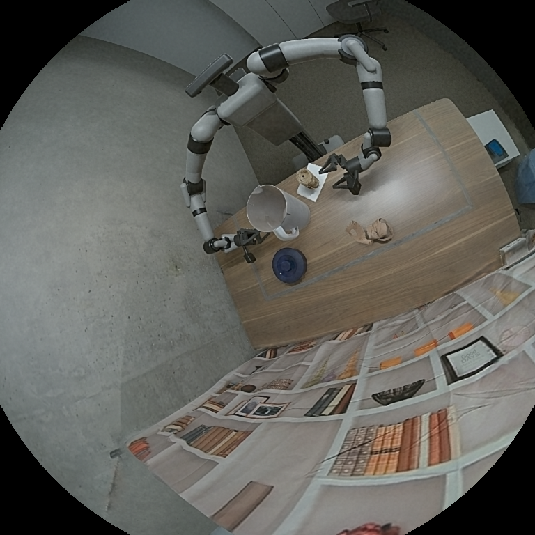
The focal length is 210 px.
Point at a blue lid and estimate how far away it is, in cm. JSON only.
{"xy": [290, 268], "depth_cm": 88.0}
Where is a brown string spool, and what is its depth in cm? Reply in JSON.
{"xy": [314, 182], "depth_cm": 77.4}
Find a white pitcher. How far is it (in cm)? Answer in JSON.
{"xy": [268, 199], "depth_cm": 78.8}
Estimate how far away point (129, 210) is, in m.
0.82
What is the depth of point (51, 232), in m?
0.49
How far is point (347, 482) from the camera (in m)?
0.15
